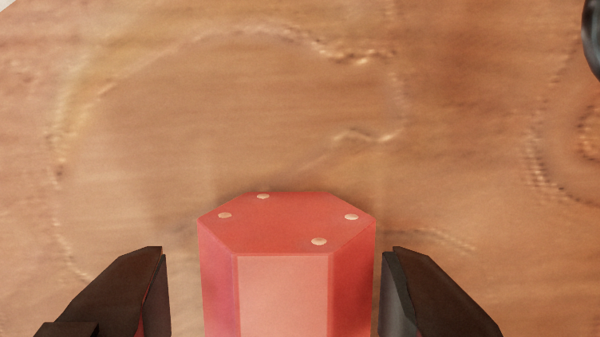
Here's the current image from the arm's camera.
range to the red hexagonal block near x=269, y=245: 118 millimetres.
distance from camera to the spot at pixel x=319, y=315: 120 millimetres.
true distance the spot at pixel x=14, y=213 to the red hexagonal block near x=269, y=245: 79 millimetres.
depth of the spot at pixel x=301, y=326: 120 millimetres.
